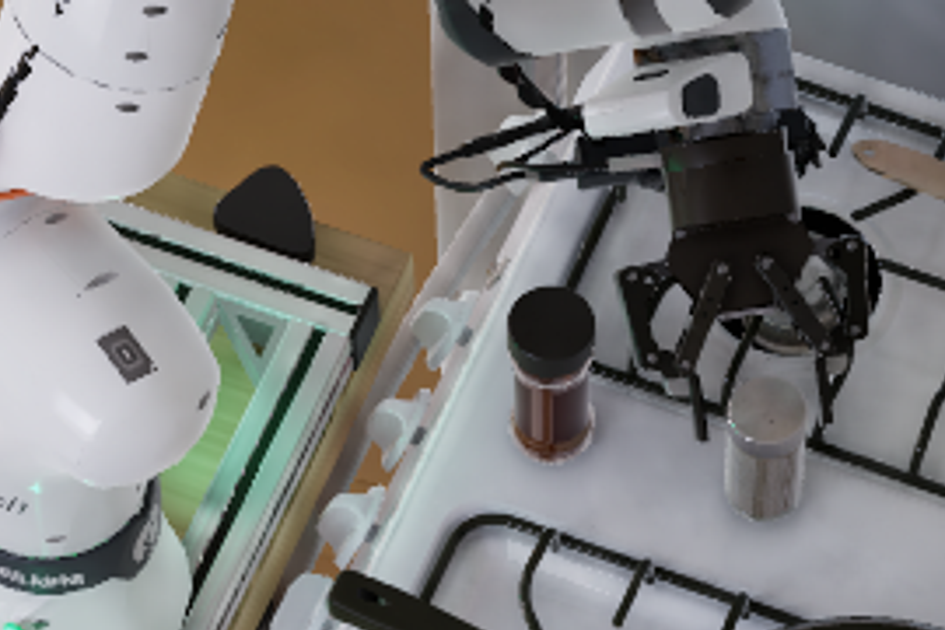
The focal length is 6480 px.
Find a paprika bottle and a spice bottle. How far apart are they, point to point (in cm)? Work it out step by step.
Paprika bottle: pixel (540, 407), depth ≈ 364.5 cm
Spice bottle: pixel (764, 481), depth ≈ 362.7 cm
Gap across the image ≈ 13.1 cm
Depth gap = 364.5 − 362.7 = 1.8 cm
Total distance = √(gap across the image² + depth gap²) = √(13.1² + 1.8²) = 13.2 cm
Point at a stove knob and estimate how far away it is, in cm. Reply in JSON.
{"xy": [355, 516], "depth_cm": 373.0}
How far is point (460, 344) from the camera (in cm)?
381.3
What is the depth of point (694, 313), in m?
3.624
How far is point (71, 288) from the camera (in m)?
3.316
